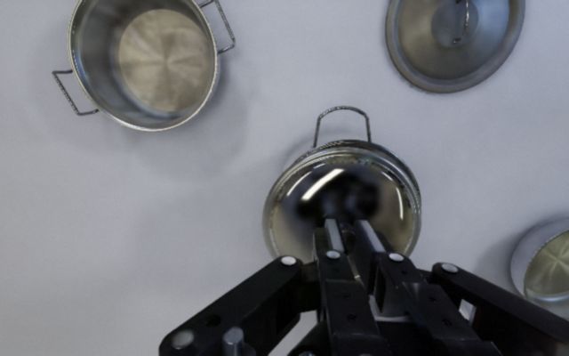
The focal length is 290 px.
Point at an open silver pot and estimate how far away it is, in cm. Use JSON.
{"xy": [163, 60], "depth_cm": 23.2}
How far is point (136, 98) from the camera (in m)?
0.24
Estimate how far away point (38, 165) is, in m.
0.26
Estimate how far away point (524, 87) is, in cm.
23.1
